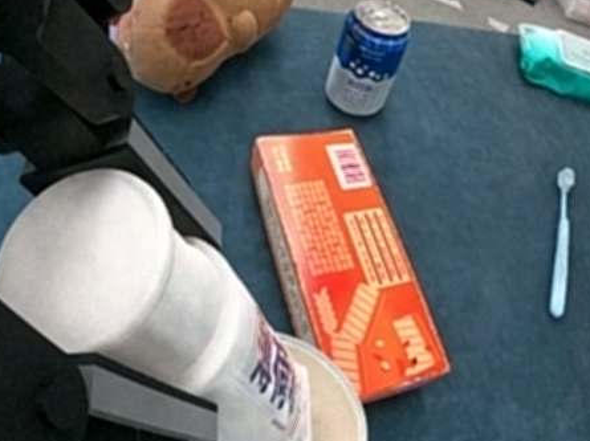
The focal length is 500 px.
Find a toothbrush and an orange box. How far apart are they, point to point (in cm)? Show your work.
Toothbrush: pixel (561, 243), depth ≈ 42.1 cm
Orange box: pixel (320, 178), depth ≈ 39.0 cm
Offset in the image plane ≈ 26.7 cm
Depth offset = 42.1 − 39.0 = 3.1 cm
Straight-line distance = √(offset in the image plane² + depth offset²) = √(26.7² + 3.1²) = 26.9 cm
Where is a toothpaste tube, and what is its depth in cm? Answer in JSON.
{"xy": [279, 401], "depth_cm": 10.4}
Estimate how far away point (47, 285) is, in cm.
6.5
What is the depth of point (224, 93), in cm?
51.4
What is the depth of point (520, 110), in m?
0.549
